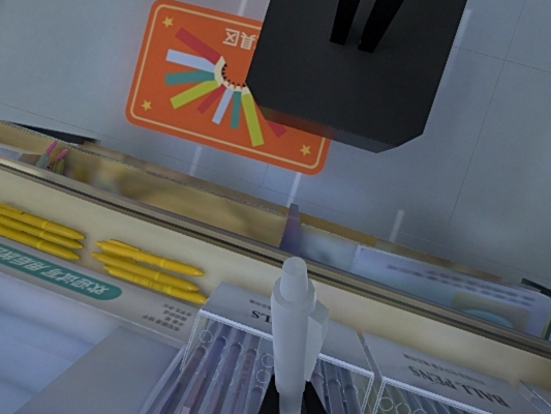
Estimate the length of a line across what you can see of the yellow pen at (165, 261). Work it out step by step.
Real size ≈ 14.3 cm
Opposite edges: (96, 241), (204, 273)
Apparent size = sqrt((204 - 96)^2 + (273 - 241)^2) = 113 px
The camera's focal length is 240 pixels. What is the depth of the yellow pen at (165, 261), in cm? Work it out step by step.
Depth = focal length * real size / apparent size = 240 * 14.3 / 113 = 30.4 cm
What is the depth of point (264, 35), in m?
0.811
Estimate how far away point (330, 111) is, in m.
0.798
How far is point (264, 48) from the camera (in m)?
0.811
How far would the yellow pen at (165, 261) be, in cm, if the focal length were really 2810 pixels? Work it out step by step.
Depth = focal length * real size / apparent size = 2810 * 14.3 / 113 = 355.6 cm
